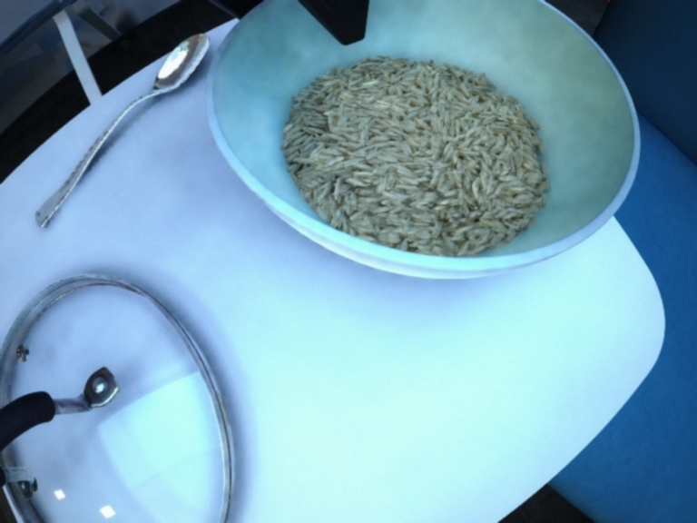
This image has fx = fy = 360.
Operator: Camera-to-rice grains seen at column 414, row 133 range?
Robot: 14.9 centimetres.
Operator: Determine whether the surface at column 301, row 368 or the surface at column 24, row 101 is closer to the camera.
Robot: The surface at column 301, row 368.
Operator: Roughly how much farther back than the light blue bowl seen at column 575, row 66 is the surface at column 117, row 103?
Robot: 9.3 centimetres.
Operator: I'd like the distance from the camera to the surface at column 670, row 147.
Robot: 37.6 centimetres.
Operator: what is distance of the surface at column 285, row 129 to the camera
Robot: 14.8 centimetres.
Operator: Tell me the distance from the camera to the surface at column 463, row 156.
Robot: 14.3 centimetres.
